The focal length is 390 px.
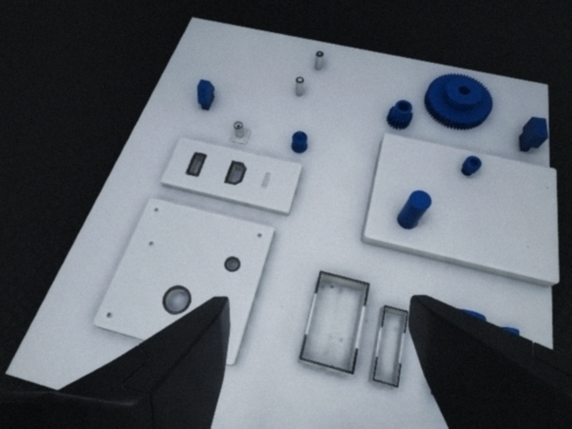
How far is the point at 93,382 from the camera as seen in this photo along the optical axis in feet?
0.200

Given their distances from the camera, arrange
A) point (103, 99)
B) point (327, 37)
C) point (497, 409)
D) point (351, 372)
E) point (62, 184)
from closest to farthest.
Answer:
point (497, 409) < point (351, 372) < point (62, 184) < point (103, 99) < point (327, 37)

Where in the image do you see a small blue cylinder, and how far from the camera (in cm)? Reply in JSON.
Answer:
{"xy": [469, 165], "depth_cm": 32.6}

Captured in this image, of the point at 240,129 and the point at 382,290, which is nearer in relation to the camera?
the point at 382,290

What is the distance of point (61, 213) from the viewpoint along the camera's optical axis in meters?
0.347

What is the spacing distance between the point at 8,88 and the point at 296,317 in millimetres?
375

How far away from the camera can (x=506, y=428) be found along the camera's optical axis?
0.227 ft

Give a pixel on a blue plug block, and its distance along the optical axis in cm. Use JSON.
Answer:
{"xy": [527, 140], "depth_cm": 35.1}

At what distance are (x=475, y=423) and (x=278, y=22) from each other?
45.2 centimetres

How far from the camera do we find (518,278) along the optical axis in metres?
0.309

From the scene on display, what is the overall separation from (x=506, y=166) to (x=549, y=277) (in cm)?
9.9

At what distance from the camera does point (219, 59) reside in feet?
1.360

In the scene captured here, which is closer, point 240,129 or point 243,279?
point 243,279

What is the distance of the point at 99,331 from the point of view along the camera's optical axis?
11.74 inches

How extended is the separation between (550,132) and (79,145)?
45.5 cm

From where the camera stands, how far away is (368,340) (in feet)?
0.969

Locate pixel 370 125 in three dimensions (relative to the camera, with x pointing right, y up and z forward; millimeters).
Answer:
(81, 85, 378)

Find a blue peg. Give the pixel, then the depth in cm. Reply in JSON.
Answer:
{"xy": [409, 214], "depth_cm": 29.9}

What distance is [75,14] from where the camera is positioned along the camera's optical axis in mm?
452

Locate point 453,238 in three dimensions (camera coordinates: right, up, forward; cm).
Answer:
(13.4, -1.9, 31.5)
